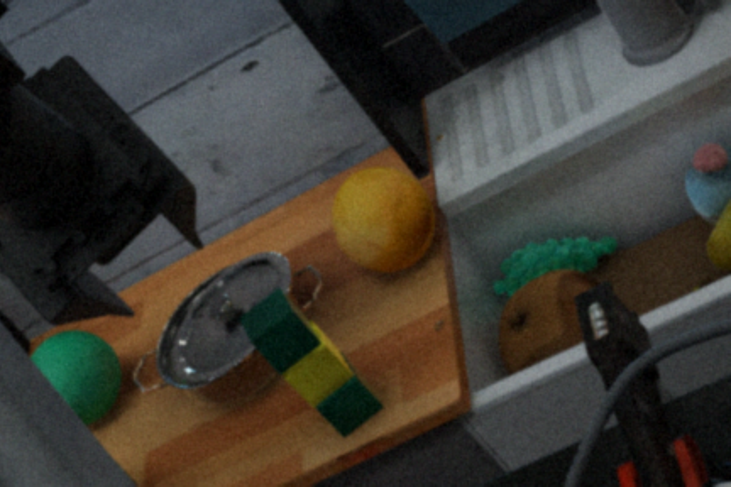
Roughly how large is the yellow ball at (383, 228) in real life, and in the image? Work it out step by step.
Actual span ≈ 6.3 cm
Endpoints: (383, 167), (383, 272)
Apparent span = 272 − 167 = 105 px
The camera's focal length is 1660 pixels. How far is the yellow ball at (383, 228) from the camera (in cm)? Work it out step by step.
Depth = focal length × actual span ÷ apparent span = 1660 × 6.3 ÷ 105 = 99.6 cm
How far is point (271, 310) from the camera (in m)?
0.917
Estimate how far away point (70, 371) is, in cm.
106.4
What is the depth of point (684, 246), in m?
1.037
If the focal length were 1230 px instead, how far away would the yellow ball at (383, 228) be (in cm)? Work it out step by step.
Depth = focal length × actual span ÷ apparent span = 1230 × 6.3 ÷ 105 = 73.8 cm
